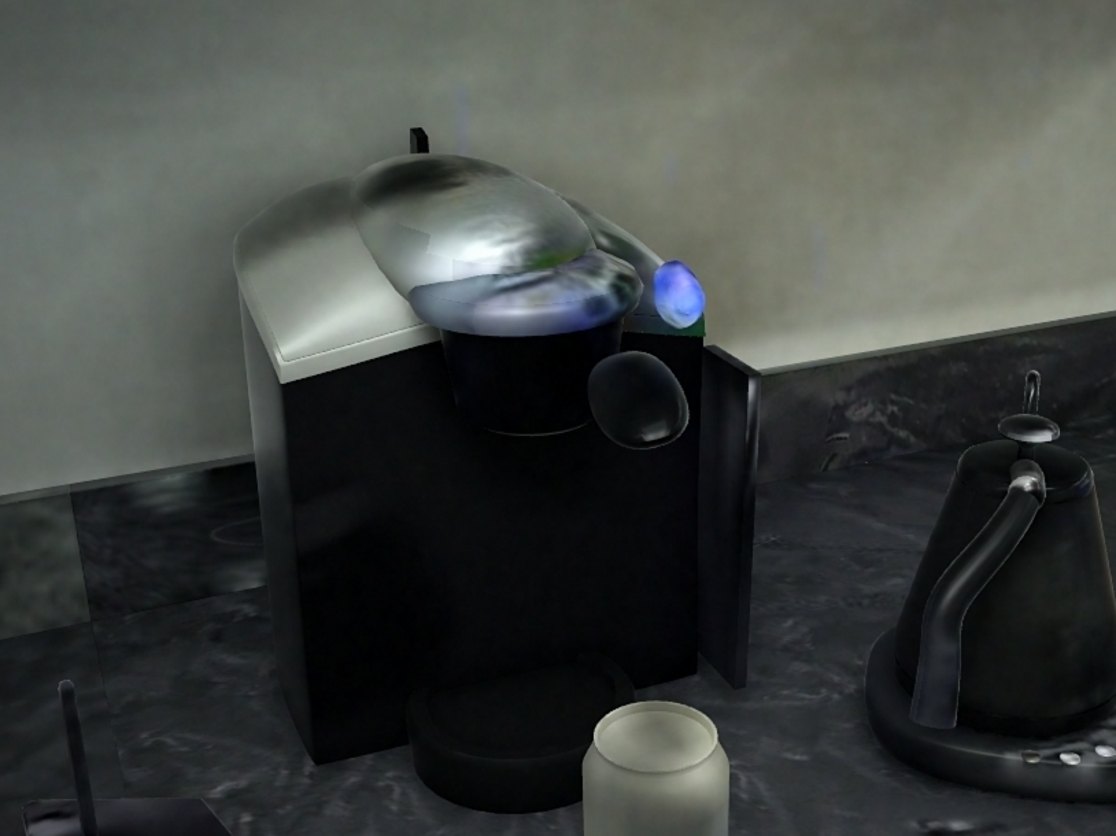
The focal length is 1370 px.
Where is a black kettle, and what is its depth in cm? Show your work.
Pixel: (1011, 625)
Edge pixels: (984, 493), (1020, 735)
Span in pixels = √((1020 - 984)² + (735 - 493)²) = 245 px
Actual span ≈ 13.8 cm
Distance = focal length × actual span / span in pixels = 1370 × 13.8 / 245 = 77.2 cm
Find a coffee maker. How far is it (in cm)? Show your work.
Pixel: (410, 404)
Edge pixels: (480, 160), (533, 670)
Span in pixels = √((533 - 480)² + (670 - 160)²) = 513 px
Actual span ≈ 30.8 cm
Distance = focal length × actual span / span in pixels = 1370 × 30.8 / 513 = 82.3 cm
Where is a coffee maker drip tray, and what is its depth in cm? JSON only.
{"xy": [490, 762], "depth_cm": 74.9}
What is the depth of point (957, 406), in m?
1.251
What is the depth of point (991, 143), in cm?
119.5
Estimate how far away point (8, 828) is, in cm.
75.0
